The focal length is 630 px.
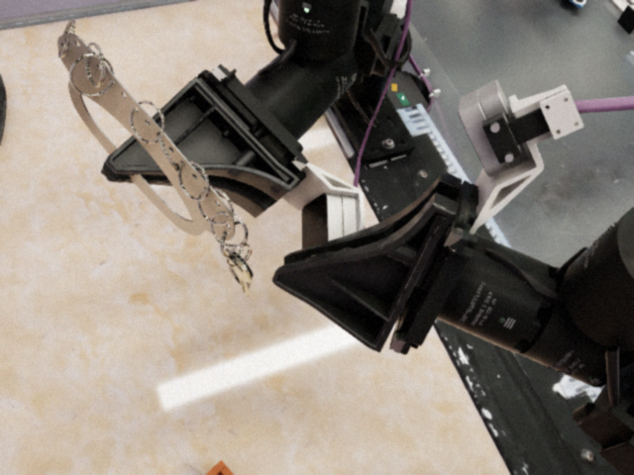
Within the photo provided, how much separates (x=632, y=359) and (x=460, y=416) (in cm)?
28.8

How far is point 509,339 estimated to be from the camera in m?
0.36

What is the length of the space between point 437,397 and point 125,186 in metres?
0.40

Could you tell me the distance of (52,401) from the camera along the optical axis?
0.57 meters

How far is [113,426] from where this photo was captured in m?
0.57

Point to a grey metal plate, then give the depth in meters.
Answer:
[203,220], 0.387 meters

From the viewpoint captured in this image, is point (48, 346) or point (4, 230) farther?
point (4, 230)

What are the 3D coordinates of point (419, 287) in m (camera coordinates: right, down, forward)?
(0.059, 0.029, 0.361)

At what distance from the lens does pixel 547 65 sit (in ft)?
2.94

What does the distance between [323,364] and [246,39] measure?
1.540ft

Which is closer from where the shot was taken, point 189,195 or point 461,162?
point 189,195

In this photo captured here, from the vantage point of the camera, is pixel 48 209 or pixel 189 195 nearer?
pixel 189 195

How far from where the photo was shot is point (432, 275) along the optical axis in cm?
34.8

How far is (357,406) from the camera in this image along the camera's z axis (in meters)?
0.60

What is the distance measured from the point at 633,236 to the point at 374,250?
0.13 m

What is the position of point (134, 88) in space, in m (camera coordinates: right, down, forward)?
(-0.227, -0.185, 0.785)

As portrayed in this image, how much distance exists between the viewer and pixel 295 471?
0.57 metres

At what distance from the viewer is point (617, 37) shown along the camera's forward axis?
950mm
